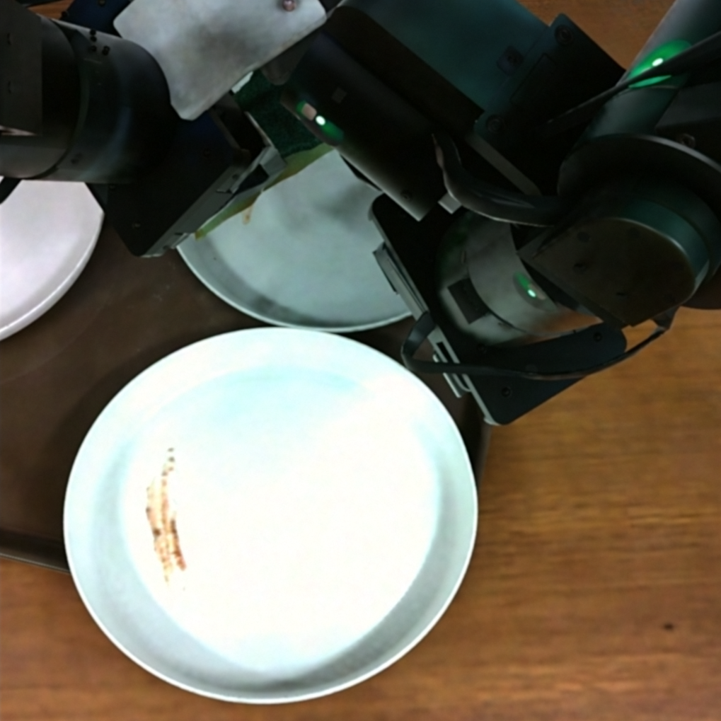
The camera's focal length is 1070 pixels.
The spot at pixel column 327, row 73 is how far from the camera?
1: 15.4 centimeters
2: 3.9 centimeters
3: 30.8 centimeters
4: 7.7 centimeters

3

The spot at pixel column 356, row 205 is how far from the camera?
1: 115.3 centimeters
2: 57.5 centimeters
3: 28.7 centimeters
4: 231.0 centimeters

2

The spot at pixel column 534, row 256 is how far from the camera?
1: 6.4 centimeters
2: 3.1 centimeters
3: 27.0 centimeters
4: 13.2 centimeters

3

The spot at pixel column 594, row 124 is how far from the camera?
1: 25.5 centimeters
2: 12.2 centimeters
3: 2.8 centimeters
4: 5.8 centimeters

1

